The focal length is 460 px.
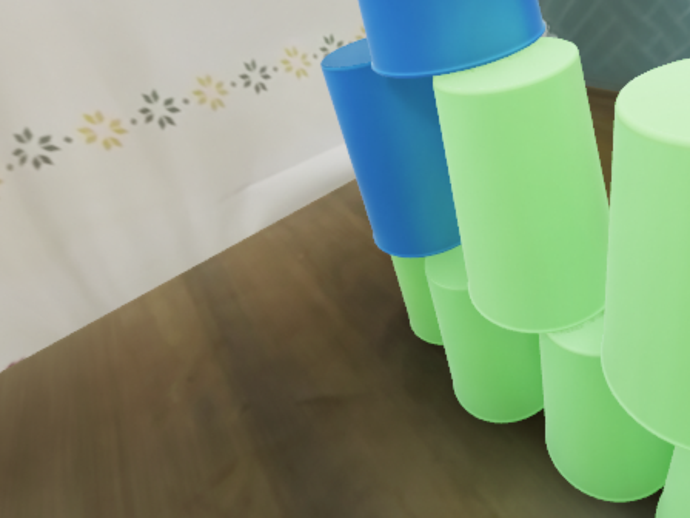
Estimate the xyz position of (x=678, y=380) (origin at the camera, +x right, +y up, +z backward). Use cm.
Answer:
(7.4, -2.9, -9.2)

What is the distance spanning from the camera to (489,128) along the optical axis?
11.4cm

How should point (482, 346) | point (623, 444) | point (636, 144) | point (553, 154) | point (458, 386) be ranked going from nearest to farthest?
point (636, 144), point (553, 154), point (623, 444), point (482, 346), point (458, 386)

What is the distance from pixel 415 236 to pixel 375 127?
0.05m

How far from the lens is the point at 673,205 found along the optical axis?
0.07 metres

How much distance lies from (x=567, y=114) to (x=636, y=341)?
0.199 feet

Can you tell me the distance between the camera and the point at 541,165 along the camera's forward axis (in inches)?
4.52

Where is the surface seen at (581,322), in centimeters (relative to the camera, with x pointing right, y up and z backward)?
(7.6, -2.2, -14.2)

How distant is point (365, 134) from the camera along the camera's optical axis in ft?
0.59

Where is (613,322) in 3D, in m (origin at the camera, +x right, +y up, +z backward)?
(0.067, -0.017, -0.108)

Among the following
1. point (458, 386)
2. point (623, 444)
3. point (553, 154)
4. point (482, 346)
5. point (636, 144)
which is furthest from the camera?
point (458, 386)

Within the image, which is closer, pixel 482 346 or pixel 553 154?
pixel 553 154

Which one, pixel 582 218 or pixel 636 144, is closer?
pixel 636 144

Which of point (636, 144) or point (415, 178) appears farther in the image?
point (415, 178)

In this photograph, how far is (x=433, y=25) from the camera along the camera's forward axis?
0.12m

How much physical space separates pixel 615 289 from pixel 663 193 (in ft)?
0.12

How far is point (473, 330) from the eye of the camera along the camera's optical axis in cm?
19.1

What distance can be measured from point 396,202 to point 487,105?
85 mm

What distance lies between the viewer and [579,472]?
176mm

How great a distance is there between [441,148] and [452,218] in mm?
31

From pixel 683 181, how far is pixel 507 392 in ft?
0.52

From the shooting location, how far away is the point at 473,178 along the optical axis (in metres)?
0.13

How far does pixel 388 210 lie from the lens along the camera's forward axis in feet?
0.65
